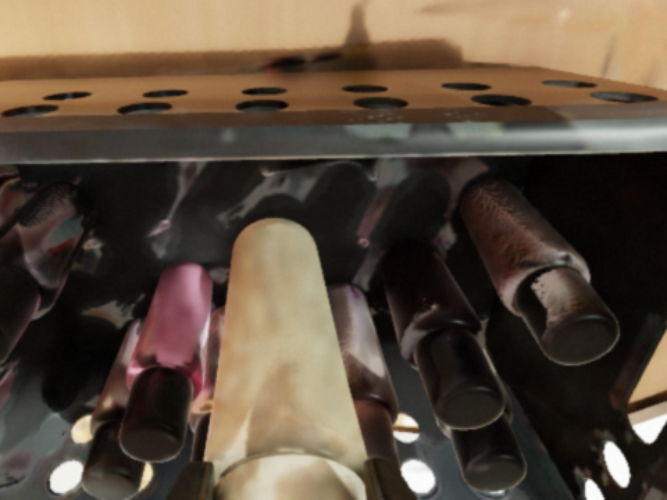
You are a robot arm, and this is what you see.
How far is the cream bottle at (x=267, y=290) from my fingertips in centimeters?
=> 4 cm
